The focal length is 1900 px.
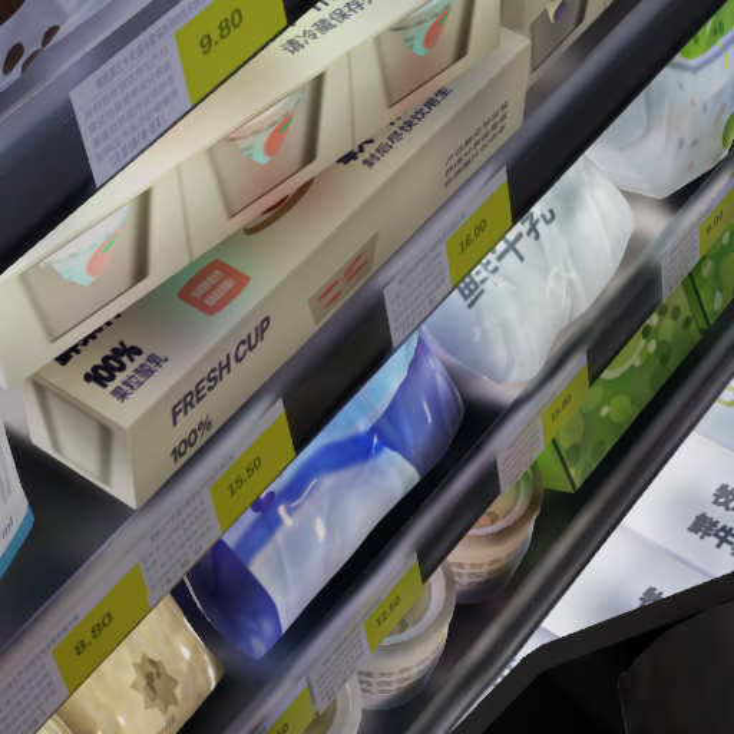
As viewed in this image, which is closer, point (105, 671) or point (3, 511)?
point (3, 511)

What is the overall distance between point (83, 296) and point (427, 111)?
181mm

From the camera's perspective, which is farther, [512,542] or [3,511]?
[512,542]

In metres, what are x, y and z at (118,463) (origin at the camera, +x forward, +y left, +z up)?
(0.714, 0.093, -0.036)

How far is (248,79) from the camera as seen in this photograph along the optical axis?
0.74 meters

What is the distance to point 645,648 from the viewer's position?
12.64 inches

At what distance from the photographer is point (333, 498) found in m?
0.95

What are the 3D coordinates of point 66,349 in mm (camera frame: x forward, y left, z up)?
(715, 113, 7)

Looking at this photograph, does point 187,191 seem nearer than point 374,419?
Yes

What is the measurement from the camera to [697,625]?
300 mm

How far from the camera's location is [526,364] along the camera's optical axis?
41.46 inches

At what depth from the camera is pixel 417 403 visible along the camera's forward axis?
98.8 centimetres

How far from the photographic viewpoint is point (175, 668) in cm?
90.2

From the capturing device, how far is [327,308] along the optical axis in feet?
2.58

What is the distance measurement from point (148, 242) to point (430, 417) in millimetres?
311

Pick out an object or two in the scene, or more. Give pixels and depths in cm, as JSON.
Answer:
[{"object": "yogurt cup pack", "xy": [268, 300], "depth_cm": 73.8}]

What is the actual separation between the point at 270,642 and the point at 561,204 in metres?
0.31

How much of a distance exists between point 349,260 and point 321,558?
218mm
